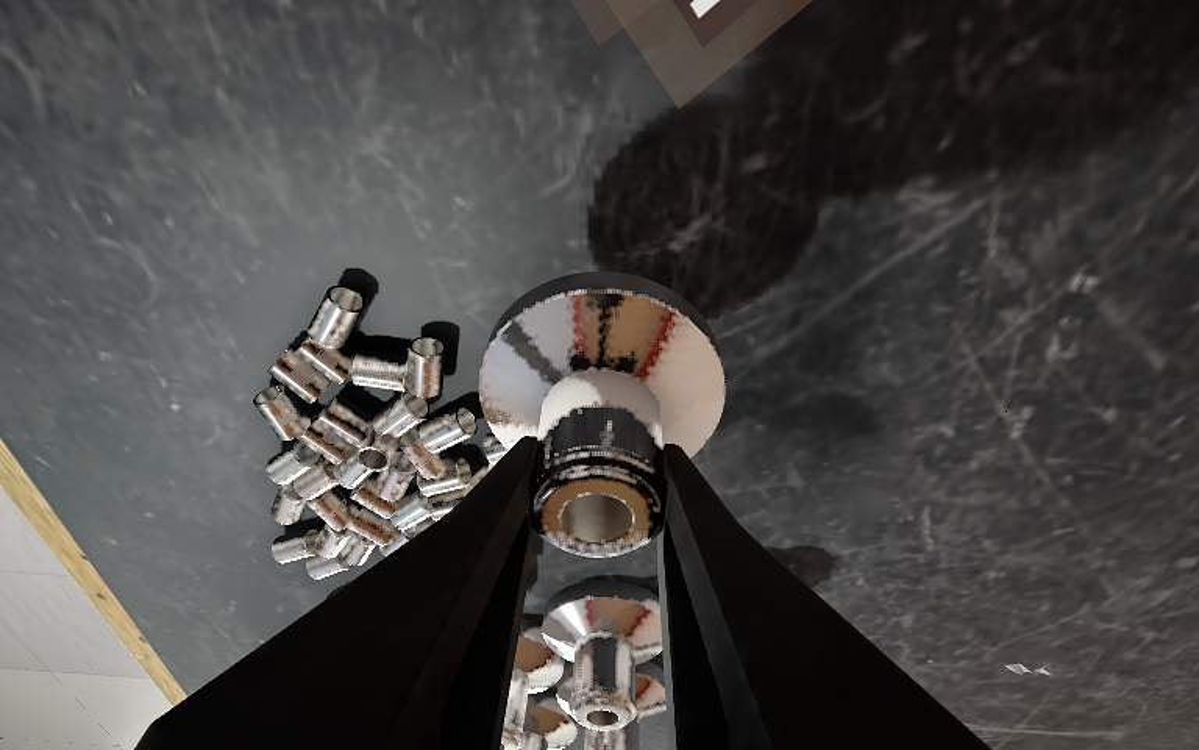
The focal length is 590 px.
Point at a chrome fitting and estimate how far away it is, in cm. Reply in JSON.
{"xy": [619, 410], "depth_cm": 11.1}
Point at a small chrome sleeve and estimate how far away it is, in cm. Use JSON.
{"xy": [331, 330], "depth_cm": 17.0}
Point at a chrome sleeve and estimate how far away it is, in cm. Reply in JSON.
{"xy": [395, 414], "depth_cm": 18.8}
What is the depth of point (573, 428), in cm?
10.7
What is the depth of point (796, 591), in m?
0.07
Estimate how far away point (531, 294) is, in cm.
12.5
